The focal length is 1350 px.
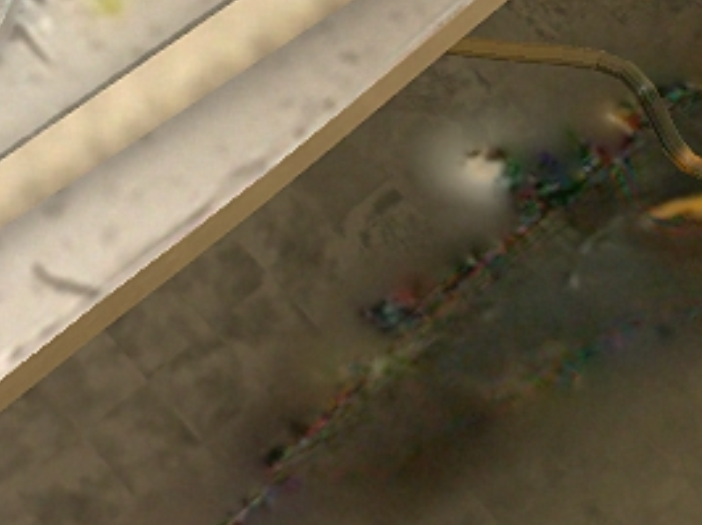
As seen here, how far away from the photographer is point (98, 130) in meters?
0.412

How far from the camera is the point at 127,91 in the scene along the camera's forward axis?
41.7cm

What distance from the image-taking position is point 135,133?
0.419 m

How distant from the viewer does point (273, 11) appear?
1.412ft

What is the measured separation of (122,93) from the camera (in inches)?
16.39
